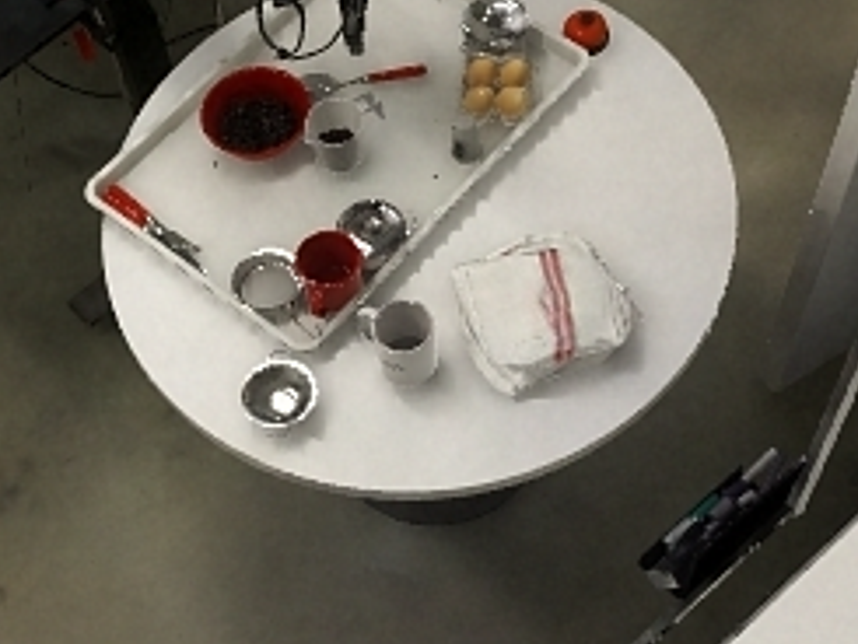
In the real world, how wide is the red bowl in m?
0.16 m.
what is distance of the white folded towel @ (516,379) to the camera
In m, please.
1.99 m.
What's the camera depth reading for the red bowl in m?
2.24 m.
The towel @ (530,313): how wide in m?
0.18 m.
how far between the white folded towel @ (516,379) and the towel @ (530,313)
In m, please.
0.09 m.
